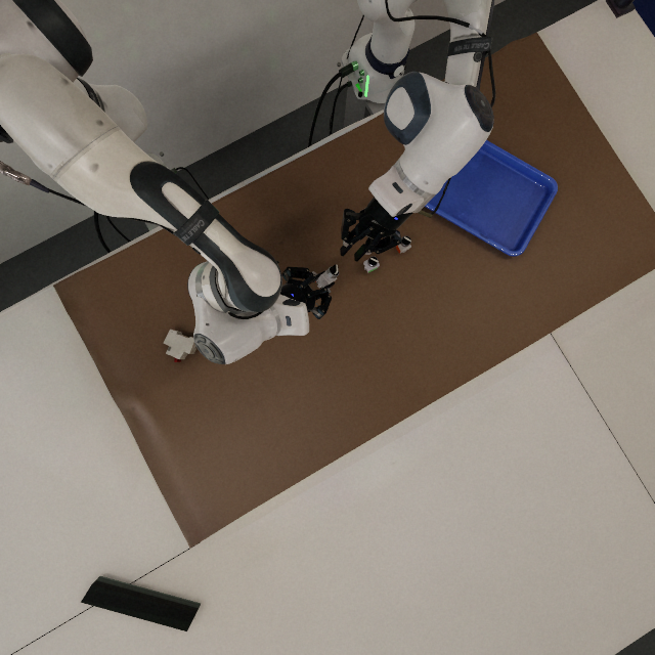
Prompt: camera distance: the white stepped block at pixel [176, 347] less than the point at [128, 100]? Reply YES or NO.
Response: NO.

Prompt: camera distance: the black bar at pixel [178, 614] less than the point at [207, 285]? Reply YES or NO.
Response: NO.

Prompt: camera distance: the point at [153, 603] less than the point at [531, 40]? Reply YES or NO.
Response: YES.

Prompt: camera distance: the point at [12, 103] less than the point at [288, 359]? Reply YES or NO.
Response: YES.

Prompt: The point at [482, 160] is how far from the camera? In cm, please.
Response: 102.1 centimeters.

